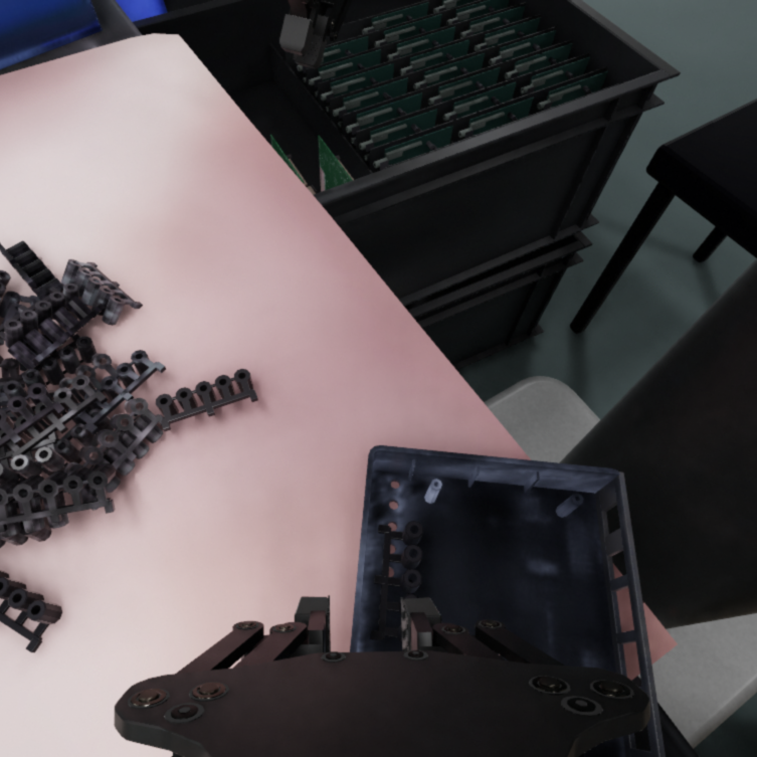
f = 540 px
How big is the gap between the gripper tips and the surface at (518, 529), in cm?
Approx. 11 centimeters
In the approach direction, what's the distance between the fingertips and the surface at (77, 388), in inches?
Approx. 4 inches
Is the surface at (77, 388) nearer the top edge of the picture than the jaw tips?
Yes
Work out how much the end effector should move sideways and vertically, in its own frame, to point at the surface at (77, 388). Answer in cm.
Left by 14 centimeters, then up by 8 centimeters
